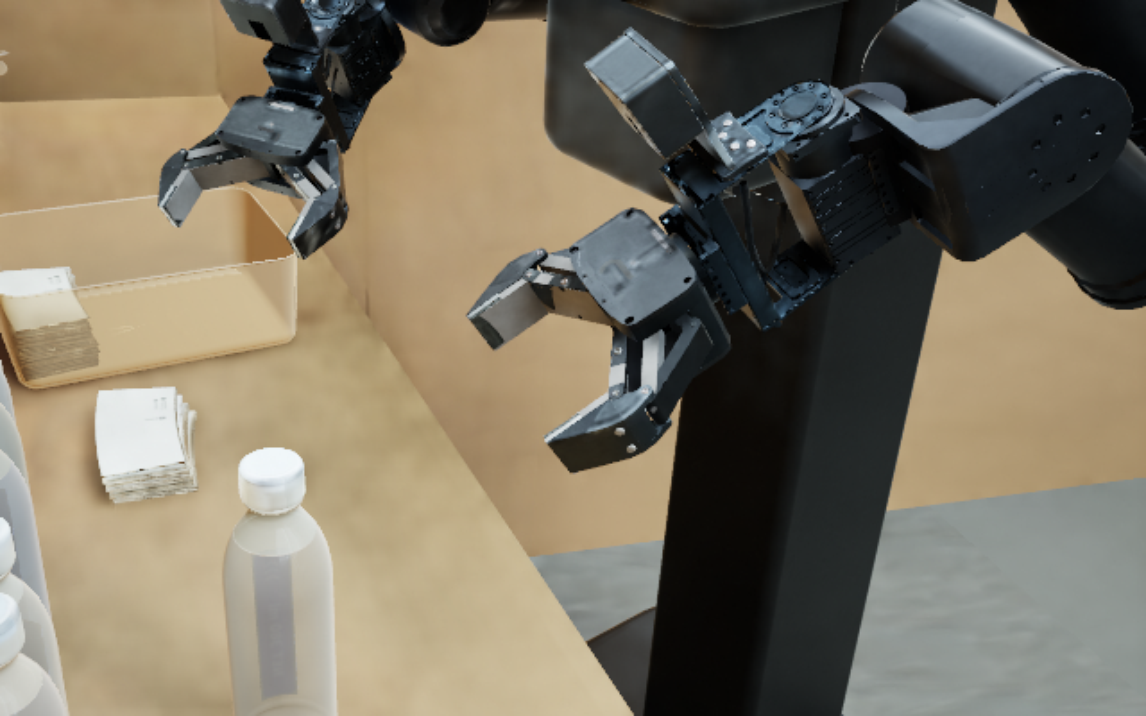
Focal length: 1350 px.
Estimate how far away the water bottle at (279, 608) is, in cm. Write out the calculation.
Real size ≈ 5.6 cm
Endpoints: (224, 611), (334, 607)
Apparent size = √((334 − 224)² + (611 − 607)²) = 110 px
Depth = focal length × real size ÷ apparent size = 1350 × 5.6 ÷ 110 = 68.7 cm
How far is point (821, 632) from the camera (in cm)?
138.5
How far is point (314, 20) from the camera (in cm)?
104.5
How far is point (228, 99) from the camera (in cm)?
174.6
